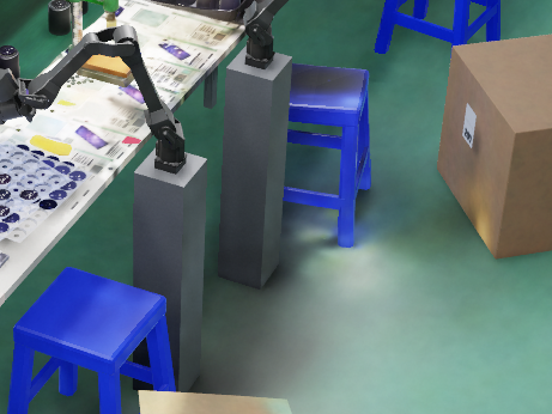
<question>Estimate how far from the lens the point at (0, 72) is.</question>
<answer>It's 4.28 m away.</answer>
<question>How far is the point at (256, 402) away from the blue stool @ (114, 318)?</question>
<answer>About 0.42 m.</answer>
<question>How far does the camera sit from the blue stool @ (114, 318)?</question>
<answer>Around 4.46 m.</answer>
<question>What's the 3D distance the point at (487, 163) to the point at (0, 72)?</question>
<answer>1.75 m</answer>
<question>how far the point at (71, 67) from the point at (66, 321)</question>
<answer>Around 0.64 m.</answer>
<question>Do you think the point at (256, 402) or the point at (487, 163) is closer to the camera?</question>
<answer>Pretty sure it's the point at (256, 402).</answer>
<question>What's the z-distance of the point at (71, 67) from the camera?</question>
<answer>Maybe 4.28 m.</answer>
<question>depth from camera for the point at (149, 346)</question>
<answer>Maybe 4.61 m.</answer>
